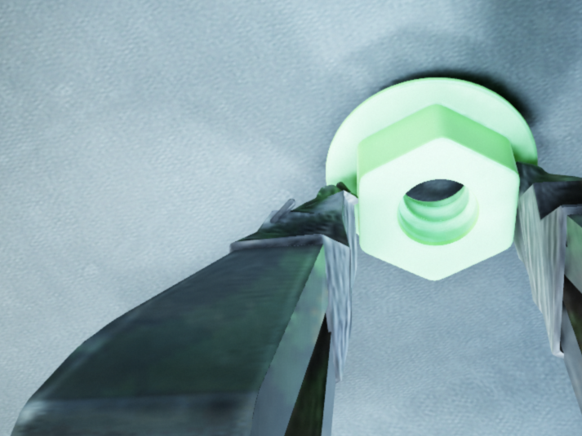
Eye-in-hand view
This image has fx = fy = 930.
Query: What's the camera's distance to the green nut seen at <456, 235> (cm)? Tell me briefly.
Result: 14.5 cm or so.
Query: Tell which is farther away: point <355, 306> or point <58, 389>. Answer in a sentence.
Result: Point <355, 306>, it's more distant.
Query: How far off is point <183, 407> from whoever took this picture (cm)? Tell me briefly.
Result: About 7.7 cm.
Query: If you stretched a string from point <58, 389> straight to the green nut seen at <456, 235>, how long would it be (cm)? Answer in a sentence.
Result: The distance is about 8.0 cm.
